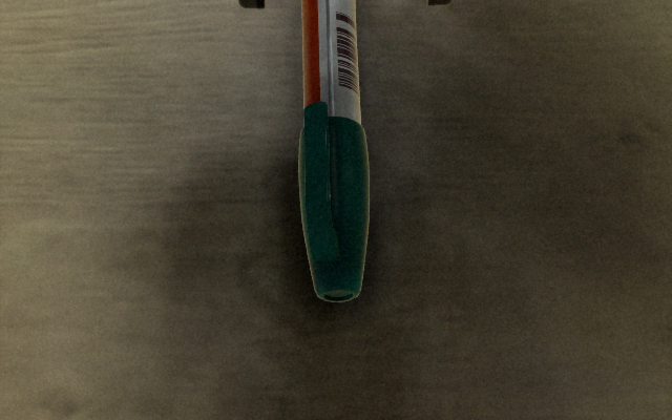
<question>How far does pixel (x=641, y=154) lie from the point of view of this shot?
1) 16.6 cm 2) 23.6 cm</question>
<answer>2</answer>
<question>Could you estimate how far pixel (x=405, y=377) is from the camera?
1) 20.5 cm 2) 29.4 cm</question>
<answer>1</answer>
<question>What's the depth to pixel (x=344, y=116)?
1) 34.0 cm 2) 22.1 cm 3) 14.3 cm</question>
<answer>2</answer>
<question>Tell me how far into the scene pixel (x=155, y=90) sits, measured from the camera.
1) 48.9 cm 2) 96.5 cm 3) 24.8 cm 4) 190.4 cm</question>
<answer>3</answer>
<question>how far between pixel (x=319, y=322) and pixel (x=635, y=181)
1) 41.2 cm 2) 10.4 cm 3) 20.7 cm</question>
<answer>2</answer>
